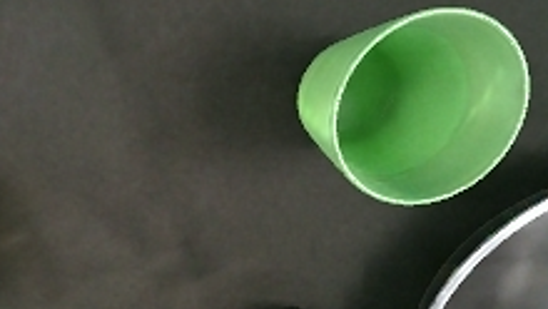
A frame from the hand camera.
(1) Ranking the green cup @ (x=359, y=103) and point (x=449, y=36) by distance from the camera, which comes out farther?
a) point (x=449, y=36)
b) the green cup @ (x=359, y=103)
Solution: b)
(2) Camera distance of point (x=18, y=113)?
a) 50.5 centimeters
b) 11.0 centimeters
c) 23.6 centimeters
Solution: c)
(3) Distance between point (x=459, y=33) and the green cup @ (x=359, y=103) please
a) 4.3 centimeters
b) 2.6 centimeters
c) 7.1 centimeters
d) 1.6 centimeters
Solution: c)
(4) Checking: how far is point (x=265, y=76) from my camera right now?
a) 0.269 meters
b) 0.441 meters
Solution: a)
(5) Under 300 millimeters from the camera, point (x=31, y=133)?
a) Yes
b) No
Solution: a)
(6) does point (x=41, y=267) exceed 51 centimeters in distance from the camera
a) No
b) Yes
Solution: a)
